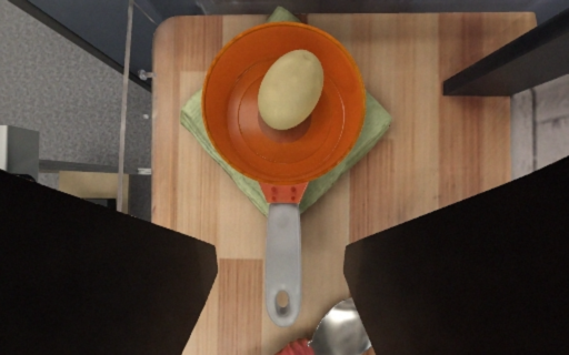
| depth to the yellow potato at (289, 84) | 11 centimetres |
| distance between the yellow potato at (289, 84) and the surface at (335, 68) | 4 centimetres |
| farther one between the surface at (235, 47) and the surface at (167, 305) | the surface at (235, 47) |
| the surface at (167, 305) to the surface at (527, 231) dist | 6 centimetres |
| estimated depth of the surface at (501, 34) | 15 centimetres |
